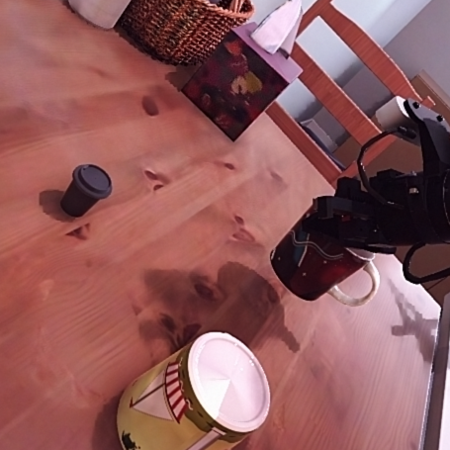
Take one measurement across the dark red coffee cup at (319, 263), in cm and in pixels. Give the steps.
True size ~ 10.6 cm
Edge pixels: (285, 236), (368, 301)
Size in pixels = sqrt((368 - 285)**2 + (301 - 236)**2) = 105 px
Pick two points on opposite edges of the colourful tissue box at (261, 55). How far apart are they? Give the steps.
True size ~ 21.0 cm
Edge pixels: (205, 114), (303, 12)
Size in pixels = sqrt((303 - 205)**2 + (114 - 12)**2) = 141 px
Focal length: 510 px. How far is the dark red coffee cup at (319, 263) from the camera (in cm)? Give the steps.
Distance = focal length * true size / size in pixels = 510 * 10.6 / 105 = 51.5 cm
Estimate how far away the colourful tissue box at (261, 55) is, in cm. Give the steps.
Distance = focal length * true size / size in pixels = 510 * 21.0 / 141 = 76.0 cm
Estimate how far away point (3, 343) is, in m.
0.339
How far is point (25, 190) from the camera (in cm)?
43.6
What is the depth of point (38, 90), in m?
0.535
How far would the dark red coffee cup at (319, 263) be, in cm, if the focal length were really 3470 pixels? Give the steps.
Distance = focal length * true size / size in pixels = 3470 * 10.6 / 105 = 350.3 cm
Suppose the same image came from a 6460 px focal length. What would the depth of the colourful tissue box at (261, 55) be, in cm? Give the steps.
Distance = focal length * true size / size in pixels = 6460 * 21.0 / 141 = 962.1 cm
